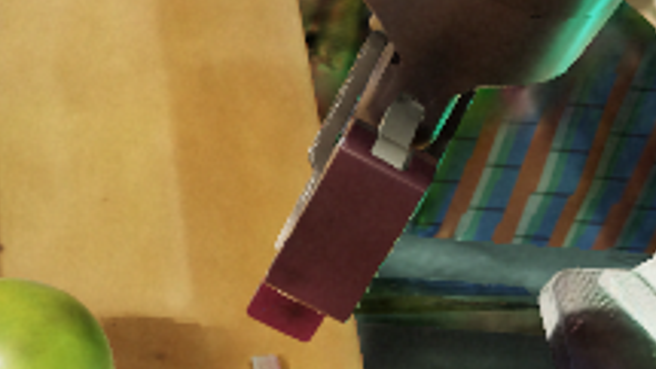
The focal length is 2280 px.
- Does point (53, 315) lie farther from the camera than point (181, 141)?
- no
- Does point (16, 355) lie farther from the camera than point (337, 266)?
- yes
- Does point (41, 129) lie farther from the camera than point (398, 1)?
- yes
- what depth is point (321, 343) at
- roughly 90.8 cm
